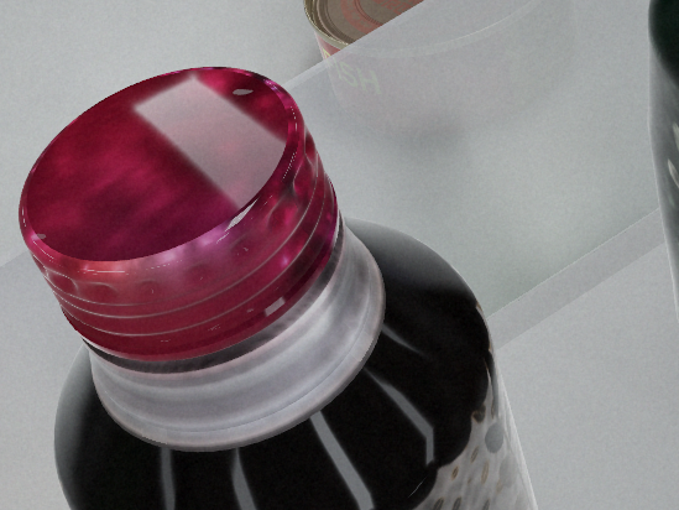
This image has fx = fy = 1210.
Report the depth value at the surface at x=515, y=442.

About 17.8 cm

Taking the surface at x=61, y=281 as the closer one, how much farther is the surface at x=291, y=3?

About 27.7 cm

Can you tell how far the surface at x=136, y=156 is from the camera?

About 14.4 cm

What's the length of the vector from the surface at x=515, y=442 to the surface at x=189, y=103?

About 7.0 cm

how far away is the surface at x=291, y=3 from the surface at x=407, y=293

About 26.9 cm

